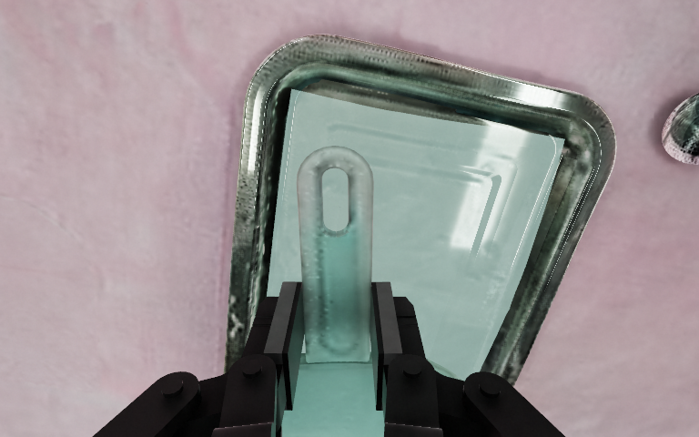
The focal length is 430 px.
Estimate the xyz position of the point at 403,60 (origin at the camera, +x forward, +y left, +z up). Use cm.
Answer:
(19.3, -2.4, 7.1)

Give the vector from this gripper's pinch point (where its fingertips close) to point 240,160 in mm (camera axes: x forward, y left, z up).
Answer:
(63, 49, 62)

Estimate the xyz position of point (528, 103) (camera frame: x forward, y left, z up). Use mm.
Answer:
(202, -84, 54)

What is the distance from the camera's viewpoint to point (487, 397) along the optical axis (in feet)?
0.335

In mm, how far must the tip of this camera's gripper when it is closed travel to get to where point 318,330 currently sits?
12

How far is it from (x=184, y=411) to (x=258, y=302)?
0.162 meters

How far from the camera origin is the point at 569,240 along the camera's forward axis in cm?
23.5

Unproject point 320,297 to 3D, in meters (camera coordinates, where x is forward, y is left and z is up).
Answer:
(0.149, 0.010, -0.027)

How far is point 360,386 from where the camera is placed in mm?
164

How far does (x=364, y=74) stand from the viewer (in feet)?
0.655

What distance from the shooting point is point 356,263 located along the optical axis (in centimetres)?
14.4

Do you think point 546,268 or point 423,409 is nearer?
point 423,409

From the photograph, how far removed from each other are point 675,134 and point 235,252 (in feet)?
0.798

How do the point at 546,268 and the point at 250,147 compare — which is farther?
the point at 546,268

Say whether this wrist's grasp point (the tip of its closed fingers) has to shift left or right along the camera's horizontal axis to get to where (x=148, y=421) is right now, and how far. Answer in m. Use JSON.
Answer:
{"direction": "left", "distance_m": 0.040}

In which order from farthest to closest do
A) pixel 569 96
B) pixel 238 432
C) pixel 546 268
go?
1. pixel 546 268
2. pixel 569 96
3. pixel 238 432

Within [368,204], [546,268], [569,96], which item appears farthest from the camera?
[546,268]

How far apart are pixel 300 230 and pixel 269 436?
65mm

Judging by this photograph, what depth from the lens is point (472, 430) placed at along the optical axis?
4.06 inches

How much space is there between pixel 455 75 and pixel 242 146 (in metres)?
0.105

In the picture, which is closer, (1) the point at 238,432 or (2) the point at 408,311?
(1) the point at 238,432

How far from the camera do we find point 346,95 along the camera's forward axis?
21.4 centimetres

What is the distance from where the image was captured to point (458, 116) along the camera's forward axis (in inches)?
8.67

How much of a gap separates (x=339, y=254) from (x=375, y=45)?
10.1cm

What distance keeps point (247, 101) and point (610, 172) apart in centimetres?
18.4

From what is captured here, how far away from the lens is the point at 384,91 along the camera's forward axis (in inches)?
8.38

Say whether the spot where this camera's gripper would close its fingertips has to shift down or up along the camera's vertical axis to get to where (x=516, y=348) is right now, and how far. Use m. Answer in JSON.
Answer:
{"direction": "down", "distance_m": 0.048}
